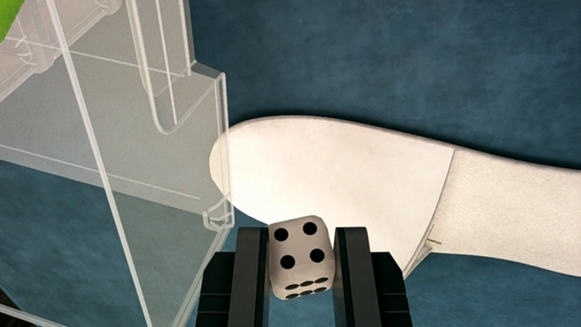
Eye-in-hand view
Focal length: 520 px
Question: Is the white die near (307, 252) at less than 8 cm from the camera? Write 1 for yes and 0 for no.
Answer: 0

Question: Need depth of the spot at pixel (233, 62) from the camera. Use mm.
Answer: 298 mm.

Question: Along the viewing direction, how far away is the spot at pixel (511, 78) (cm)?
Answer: 25.3 cm.

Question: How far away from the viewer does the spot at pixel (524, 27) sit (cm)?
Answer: 23.4 cm.

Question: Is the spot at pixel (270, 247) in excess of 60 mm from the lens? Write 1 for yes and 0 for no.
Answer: 1

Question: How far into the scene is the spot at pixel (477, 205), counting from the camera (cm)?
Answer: 30.5 cm.

